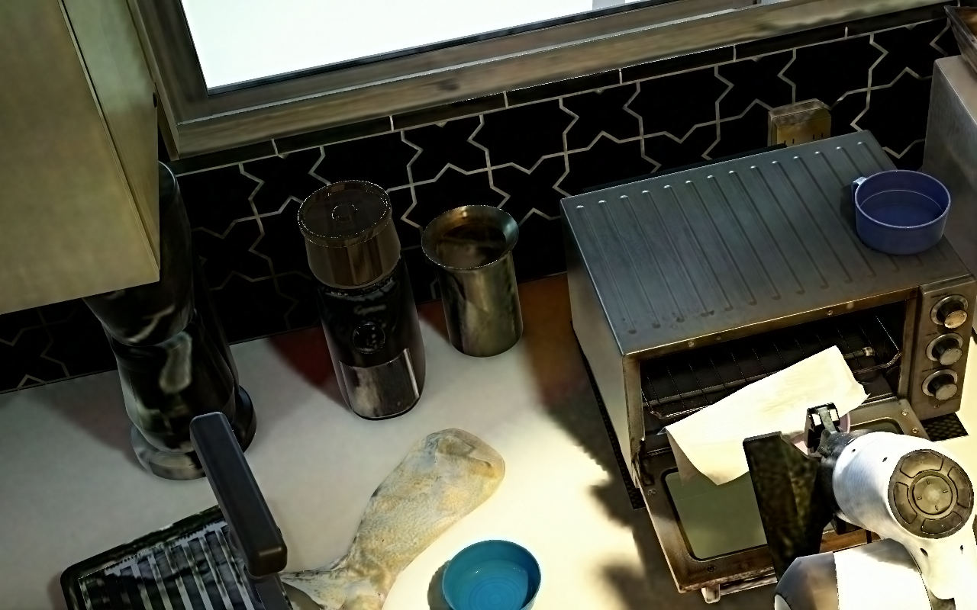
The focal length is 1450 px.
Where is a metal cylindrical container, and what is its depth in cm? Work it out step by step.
Pixel: (484, 278)
Edges: (468, 205), (475, 356)
Size in the image = sqrt((475 - 468)^2 + (356 - 205)^2) = 151 px
Actual size: about 20.9 cm
Distance from the camera = focal length * actual size / size in the image = 1450 * 20.9 / 151 = 200.7 cm
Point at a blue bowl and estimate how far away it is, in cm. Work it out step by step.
Pixel: (920, 216)
Edges: (855, 213), (947, 213)
Size in the image = 947 - 855 = 92 px
Actual size: about 10.2 cm
Distance from the camera = focal length * actual size / size in the image = 1450 * 10.2 / 92 = 160.8 cm
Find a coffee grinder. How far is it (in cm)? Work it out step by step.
Pixel: (337, 245)
Edges: (337, 182), (393, 417)
Size in the image = sqrt((393 - 337)^2 + (417 - 182)^2) = 242 px
Actual size: about 32.2 cm
Distance from the camera = focal length * actual size / size in the image = 1450 * 32.2 / 242 = 192.9 cm
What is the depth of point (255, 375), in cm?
204.5
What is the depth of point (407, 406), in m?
1.945
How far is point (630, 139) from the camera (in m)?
1.986
